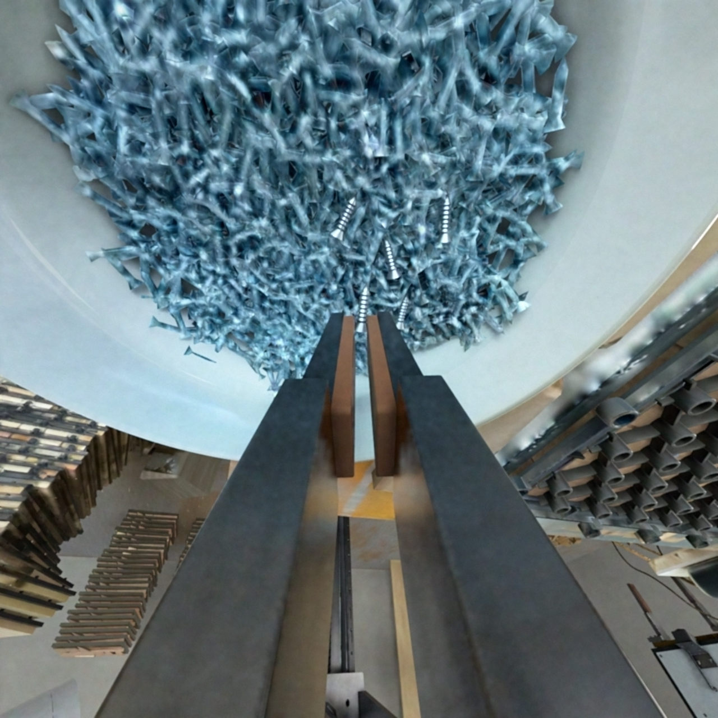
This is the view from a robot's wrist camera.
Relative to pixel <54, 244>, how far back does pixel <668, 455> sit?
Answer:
About 8.1 cm.
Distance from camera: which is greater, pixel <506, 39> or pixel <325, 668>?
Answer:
Pixel <506, 39>.
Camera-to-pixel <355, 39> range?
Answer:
About 6.2 cm.
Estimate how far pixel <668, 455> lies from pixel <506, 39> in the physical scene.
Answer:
About 21.8 cm.
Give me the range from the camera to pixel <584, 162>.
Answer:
About 7.3 cm.
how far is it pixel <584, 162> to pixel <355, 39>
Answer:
About 6.5 cm.
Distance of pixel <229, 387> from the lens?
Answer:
About 10.9 cm.
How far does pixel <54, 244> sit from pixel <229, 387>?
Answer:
About 6.4 cm.
